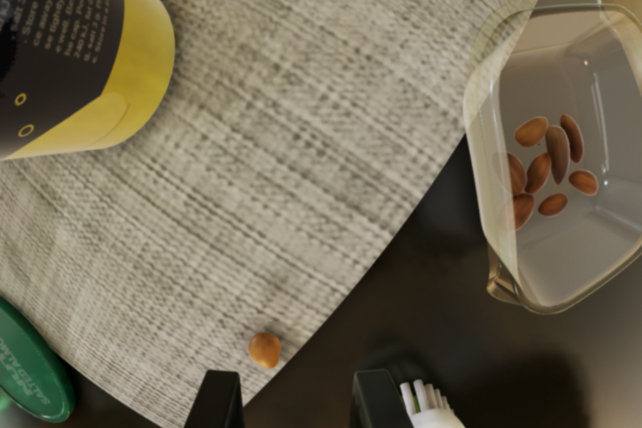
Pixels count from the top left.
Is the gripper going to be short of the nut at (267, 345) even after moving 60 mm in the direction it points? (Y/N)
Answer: N.
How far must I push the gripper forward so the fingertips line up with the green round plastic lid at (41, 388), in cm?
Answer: Around 4.8 cm.
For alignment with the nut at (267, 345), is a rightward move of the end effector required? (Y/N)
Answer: N.
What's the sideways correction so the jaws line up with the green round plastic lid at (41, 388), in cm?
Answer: Left: 13.9 cm.
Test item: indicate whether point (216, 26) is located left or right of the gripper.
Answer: Left.
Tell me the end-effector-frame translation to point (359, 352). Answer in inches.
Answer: Right: 0.9 in, down: 0.6 in, forward: 1.8 in.
